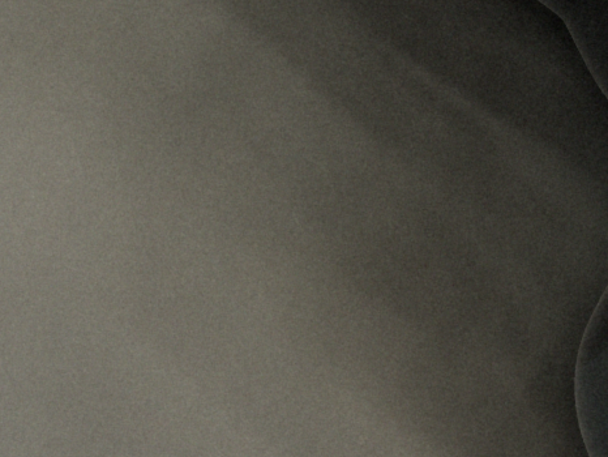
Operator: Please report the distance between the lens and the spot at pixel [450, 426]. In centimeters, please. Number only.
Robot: 40.2
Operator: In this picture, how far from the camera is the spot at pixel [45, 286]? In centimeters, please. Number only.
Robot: 38.7
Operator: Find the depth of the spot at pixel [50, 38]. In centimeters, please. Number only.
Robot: 40.8
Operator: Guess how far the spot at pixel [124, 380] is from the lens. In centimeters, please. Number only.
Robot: 38.4
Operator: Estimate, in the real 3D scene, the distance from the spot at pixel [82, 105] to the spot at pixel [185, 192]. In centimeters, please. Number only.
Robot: 1.5
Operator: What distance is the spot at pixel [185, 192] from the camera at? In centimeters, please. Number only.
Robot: 40.4
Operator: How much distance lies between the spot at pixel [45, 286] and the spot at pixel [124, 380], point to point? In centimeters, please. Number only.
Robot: 1.3
